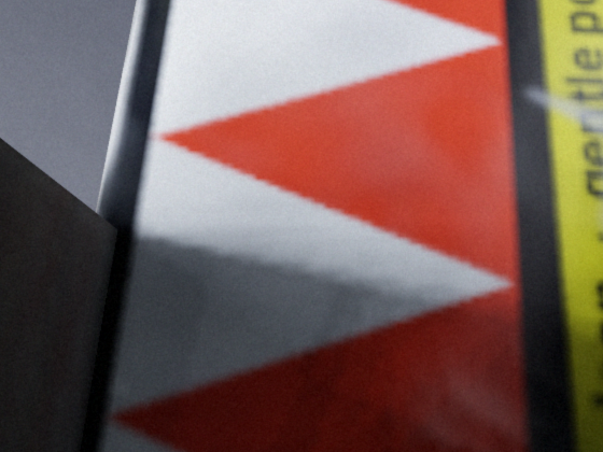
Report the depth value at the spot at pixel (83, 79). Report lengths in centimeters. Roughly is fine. 26 cm.
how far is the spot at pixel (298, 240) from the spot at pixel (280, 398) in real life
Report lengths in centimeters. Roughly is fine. 1 cm.
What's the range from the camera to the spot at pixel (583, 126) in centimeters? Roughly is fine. 6 cm.
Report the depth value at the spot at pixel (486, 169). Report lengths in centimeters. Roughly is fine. 6 cm.
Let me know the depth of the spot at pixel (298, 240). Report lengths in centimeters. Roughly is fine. 6 cm.
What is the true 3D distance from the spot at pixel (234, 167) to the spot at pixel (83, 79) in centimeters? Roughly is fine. 21 cm.
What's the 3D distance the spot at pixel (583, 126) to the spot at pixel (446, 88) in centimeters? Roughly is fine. 1 cm.
